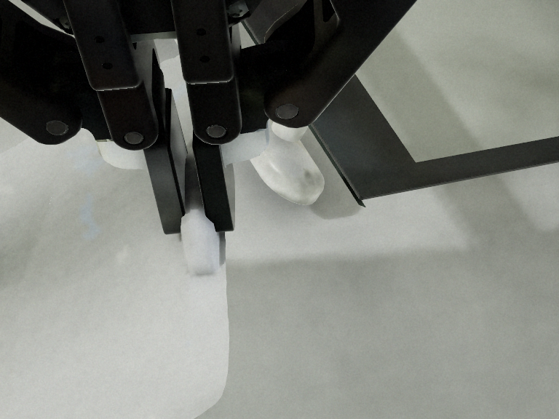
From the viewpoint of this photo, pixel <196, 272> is 51.2 centimeters away.
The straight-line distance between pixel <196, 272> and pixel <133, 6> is 8.8 centimeters.
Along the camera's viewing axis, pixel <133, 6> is 45.2 centimeters out.
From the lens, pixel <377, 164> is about 65.8 centimeters away.
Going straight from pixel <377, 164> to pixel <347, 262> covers 5.3 centimeters.
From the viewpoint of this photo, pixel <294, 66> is 48.4 centimeters away.
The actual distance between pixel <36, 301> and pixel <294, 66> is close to 11.3 centimeters.
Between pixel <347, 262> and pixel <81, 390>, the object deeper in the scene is pixel <347, 262>.
